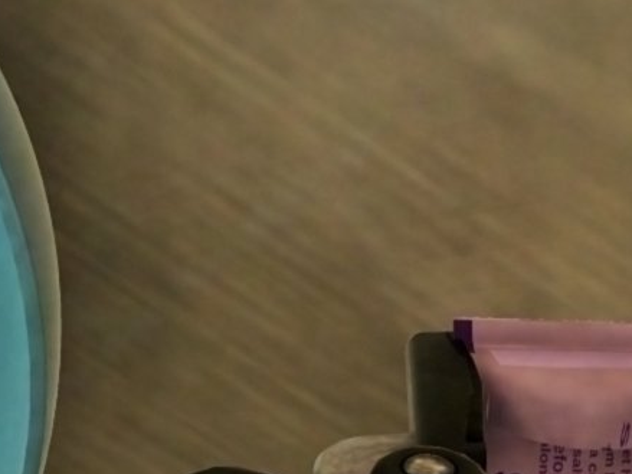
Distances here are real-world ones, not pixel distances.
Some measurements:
Between point (125, 422) and point (533, 157), how far is it?
Answer: about 95 millimetres
Between point (310, 172) and point (110, 97), how far is it?
Answer: about 39 millimetres
Between point (612, 447) and point (621, 200), how far is it?
Answer: about 84 millimetres
